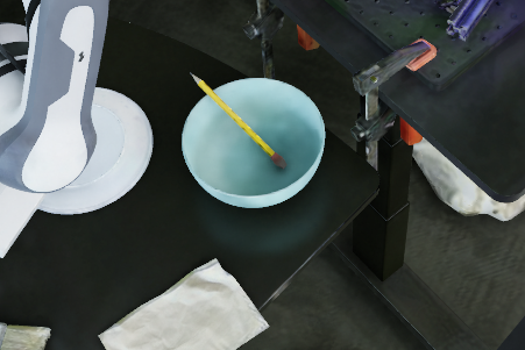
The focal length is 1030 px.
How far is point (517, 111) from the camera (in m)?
1.15
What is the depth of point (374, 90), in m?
1.17
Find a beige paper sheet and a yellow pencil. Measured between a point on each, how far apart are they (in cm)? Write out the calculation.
Beige paper sheet: at (190, 318), depth: about 116.1 cm
Yellow pencil: at (238, 120), depth: about 124.5 cm
Difference in the image plane: about 23.2 cm
Depth difference = 124.5 - 116.1 = 8.4 cm
Total distance = sqrt(difference in the image plane^2 + depth difference^2) = sqrt(23.2^2 + 8.4^2) = 24.7 cm
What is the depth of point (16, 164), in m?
0.93
